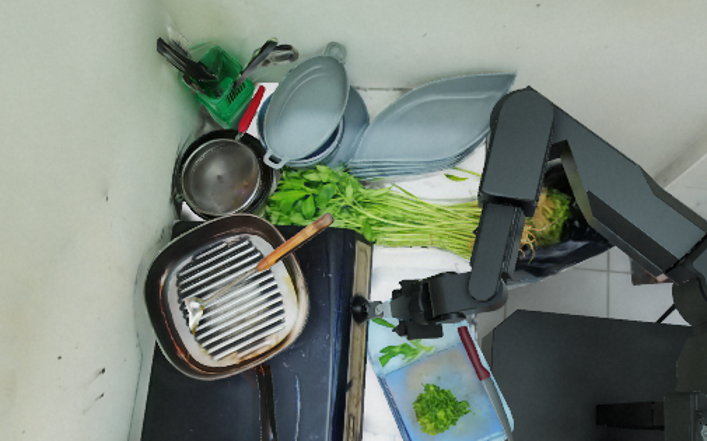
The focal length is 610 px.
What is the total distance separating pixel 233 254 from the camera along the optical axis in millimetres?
1069

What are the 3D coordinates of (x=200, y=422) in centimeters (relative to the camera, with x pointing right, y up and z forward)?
(-26.1, -34.5, 100.8)

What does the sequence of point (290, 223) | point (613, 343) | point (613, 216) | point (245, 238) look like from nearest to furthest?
1. point (613, 216)
2. point (245, 238)
3. point (290, 223)
4. point (613, 343)

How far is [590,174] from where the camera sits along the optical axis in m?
0.927

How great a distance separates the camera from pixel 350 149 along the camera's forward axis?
1228 millimetres

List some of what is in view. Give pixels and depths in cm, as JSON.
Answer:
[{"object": "leaf shaped platter", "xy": [406, 122], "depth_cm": 121.4}, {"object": "cutting board", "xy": [398, 382], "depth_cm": 109.8}]

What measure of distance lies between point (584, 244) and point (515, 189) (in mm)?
708

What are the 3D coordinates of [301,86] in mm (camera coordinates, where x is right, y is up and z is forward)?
(-102, 257, 1189)

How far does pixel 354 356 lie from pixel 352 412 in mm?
96

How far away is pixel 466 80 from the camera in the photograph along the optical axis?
3.947 ft

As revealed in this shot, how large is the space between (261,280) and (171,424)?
293 millimetres

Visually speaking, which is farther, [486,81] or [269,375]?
[486,81]

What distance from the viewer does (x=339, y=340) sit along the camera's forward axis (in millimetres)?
1044

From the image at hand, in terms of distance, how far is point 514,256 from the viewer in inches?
37.77

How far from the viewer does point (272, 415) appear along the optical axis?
0.923 meters

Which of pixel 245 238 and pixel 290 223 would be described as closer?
pixel 245 238

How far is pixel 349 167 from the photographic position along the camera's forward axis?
116.0cm

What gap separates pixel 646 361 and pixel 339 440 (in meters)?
1.016
